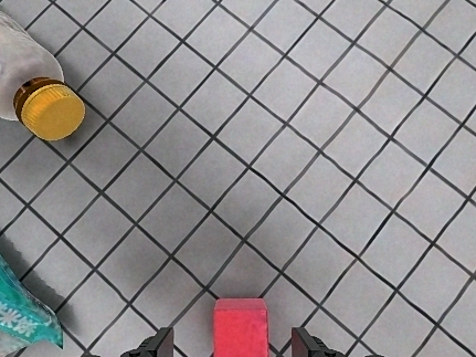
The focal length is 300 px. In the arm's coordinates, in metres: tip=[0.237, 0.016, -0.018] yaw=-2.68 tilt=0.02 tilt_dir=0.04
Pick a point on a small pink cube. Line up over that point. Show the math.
Small pink cube: pixel (245, 325)
Going straight down, the gripper lands at: (233, 333)
Gap right in the image ≈ 0.009 m
Gap up in the image ≈ 0.004 m
Image right, in the arm's axes = (cos(yaw), sin(yaw)) = (cos(-2.68), sin(-2.68)) = (-0.895, -0.445)
Image up, in the arm's axes = (-sin(yaw), cos(yaw)) = (0.445, -0.895)
Move = gap right × image right + gap up × image up = 0.009 × (-0.895, -0.445) + 0.004 × (0.445, -0.895) = (-0.006, -0.008) m
Target = tip + move = (0.237, 0.016) + (-0.006, -0.008) = (0.231, 0.008) m
Distance to move = √((-0.006)² + (-0.008)²) = 0.010 m
Lined up already (within 0.02 m)? 0.010 < 0.02, so yes
